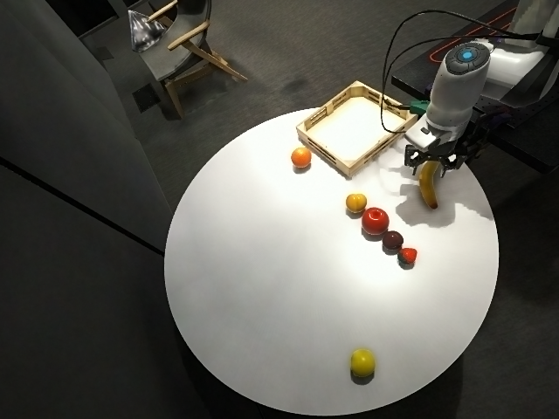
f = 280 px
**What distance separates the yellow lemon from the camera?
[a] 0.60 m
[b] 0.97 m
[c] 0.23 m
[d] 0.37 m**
a

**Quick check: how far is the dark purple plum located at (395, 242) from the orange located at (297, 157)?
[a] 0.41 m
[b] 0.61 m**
a

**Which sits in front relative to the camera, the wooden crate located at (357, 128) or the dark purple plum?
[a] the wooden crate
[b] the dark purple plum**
b

